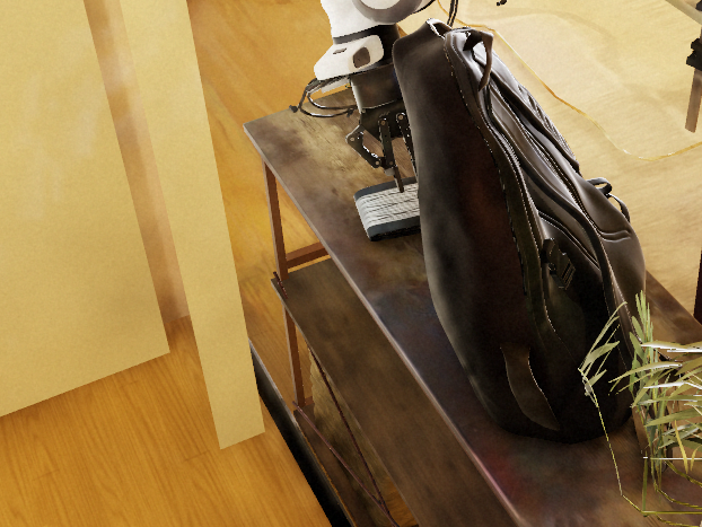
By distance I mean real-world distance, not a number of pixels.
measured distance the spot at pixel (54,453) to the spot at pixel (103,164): 0.6 m.
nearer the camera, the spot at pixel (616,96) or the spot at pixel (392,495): The spot at pixel (392,495).
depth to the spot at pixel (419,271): 1.7 m.
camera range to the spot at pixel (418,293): 1.7 m.
